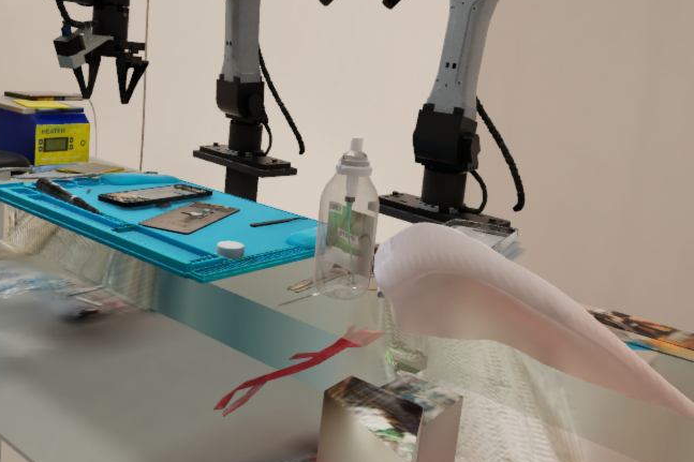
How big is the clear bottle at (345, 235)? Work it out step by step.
Physical span ≈ 12.5 cm
Opposite edges: (338, 299), (352, 175)
Apparent span = √((352 − 338)² + (299 − 175)²) = 125 px
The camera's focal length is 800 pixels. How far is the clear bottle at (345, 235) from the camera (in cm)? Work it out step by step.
Depth = focal length × physical span ÷ apparent span = 800 × 12.5 ÷ 125 = 80.0 cm
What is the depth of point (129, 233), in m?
0.96
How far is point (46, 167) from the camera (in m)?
1.28
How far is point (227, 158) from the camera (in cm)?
149.5
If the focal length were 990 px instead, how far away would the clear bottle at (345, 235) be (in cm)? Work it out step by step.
Depth = focal length × physical span ÷ apparent span = 990 × 12.5 ÷ 125 = 99.0 cm
